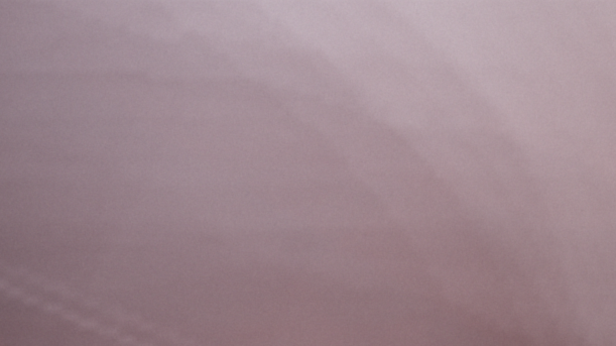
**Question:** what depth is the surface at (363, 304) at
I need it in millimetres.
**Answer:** 57

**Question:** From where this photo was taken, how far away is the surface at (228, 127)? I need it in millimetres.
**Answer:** 54

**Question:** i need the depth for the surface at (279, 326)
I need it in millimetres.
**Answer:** 58

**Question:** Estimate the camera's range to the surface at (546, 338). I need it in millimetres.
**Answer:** 58

